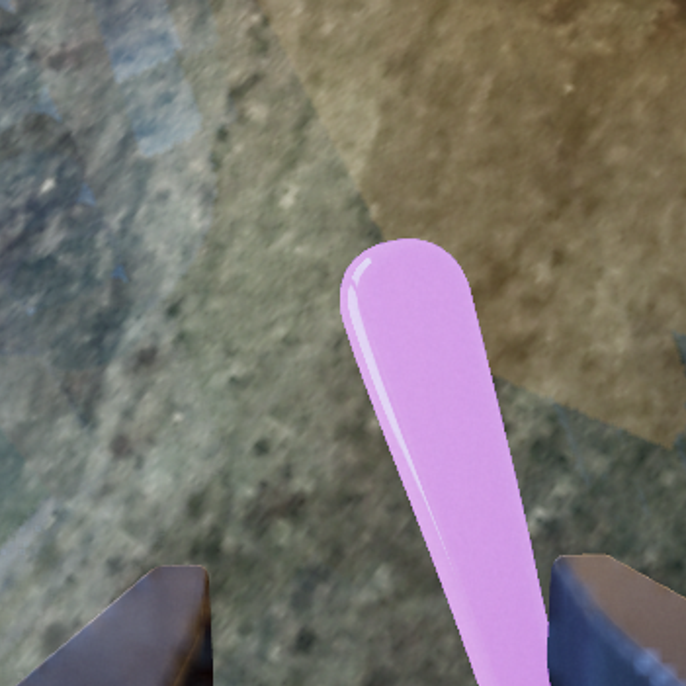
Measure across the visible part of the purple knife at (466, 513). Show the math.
True size ≈ 1.7 cm
Endpoints: (420, 525), (521, 500)
Apparent size = √((521 − 420)² + (525 − 500)²) = 104 px
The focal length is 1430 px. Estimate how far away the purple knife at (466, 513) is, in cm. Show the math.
Distance = focal length × true size ÷ apparent size = 1430 × 1.7 ÷ 104 = 23.4 cm
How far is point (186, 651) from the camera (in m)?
0.091
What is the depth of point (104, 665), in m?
0.088
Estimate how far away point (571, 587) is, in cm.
10.2
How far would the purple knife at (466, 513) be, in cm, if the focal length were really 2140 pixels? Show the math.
Distance = focal length × true size ÷ apparent size = 2140 × 1.7 ÷ 104 = 35.0 cm
